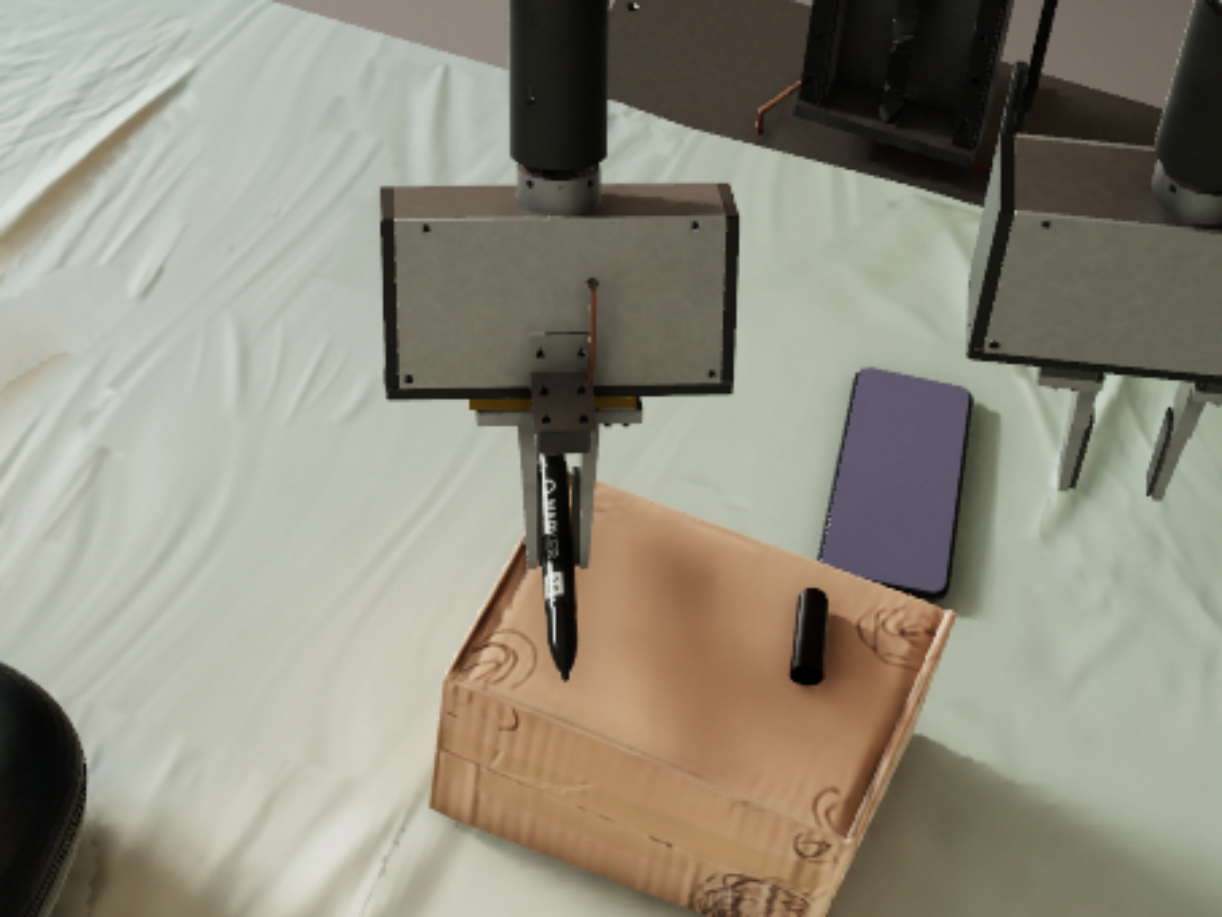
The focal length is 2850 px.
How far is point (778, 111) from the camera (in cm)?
220.1
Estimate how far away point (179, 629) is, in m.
1.440
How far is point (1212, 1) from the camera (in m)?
1.003
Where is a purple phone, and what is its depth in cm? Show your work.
Position in the image: (891, 476)
Edges: (834, 470), (959, 496)
Size in pixels = sqrt((959 - 834)^2 + (496 - 470)^2) = 128 px
Real size ≈ 6.8 cm
Depth = focal length * real size / size in pixels = 2850 * 6.8 / 128 = 151.4 cm
